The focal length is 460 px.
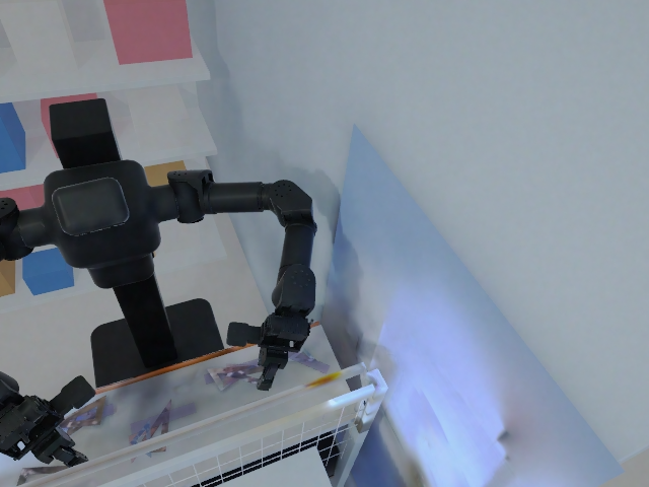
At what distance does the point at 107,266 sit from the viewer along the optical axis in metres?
1.326

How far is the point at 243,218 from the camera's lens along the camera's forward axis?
276.6 cm

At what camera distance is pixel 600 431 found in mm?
636

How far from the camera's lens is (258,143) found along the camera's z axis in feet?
6.650

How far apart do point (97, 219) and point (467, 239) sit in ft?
2.706

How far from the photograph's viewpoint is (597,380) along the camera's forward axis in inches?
24.43

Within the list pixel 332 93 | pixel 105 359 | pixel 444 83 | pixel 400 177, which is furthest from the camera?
pixel 105 359

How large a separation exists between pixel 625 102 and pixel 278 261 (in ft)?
5.877

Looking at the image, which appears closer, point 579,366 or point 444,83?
point 579,366

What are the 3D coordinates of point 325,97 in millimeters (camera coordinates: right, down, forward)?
(1, -391, 1240)

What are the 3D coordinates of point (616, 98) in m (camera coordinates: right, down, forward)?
(0.321, -0.159, 0.508)

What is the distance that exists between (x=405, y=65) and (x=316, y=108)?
1.578 ft

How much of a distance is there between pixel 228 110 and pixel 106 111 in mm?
1190

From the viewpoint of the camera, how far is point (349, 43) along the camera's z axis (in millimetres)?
1044

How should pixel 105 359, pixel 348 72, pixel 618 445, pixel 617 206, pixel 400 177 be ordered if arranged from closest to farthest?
pixel 617 206, pixel 618 445, pixel 400 177, pixel 348 72, pixel 105 359

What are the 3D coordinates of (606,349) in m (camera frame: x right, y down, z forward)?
(0.364, 0.137, 0.595)

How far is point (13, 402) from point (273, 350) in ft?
1.669

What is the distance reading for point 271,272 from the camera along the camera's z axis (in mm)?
2398

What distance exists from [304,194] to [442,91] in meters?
0.480

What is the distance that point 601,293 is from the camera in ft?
1.913

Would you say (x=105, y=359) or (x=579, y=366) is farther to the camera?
(x=105, y=359)

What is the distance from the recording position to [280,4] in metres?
1.386
